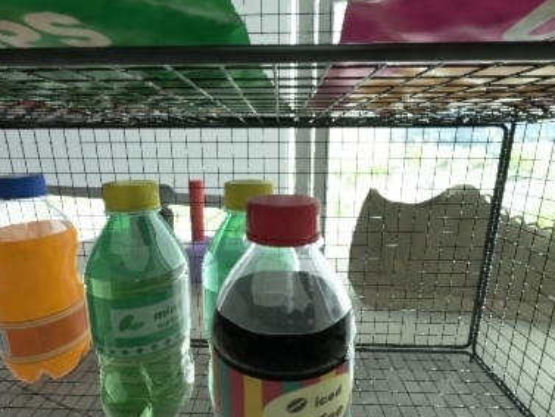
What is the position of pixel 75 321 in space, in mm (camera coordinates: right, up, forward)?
(-166, -93, 245)

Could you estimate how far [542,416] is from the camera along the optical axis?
232 mm

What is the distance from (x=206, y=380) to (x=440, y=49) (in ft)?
0.929

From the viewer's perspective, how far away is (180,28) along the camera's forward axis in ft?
0.255

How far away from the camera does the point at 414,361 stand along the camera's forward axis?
28.9cm

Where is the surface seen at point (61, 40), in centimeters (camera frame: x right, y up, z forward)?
(-5.8, 4.5, 8.0)

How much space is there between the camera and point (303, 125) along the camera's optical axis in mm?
243

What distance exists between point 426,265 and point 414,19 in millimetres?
347

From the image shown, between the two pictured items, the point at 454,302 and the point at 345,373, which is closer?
the point at 345,373

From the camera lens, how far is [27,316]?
0.724 feet

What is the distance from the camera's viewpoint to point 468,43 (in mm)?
62

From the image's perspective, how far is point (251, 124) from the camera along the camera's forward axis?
0.241 metres

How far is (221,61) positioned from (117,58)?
2.2cm

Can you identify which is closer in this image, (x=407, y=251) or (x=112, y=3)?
(x=112, y=3)

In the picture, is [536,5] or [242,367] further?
[242,367]

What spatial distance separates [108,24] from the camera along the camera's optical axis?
0.071 meters

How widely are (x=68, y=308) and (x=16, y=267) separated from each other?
0.164ft
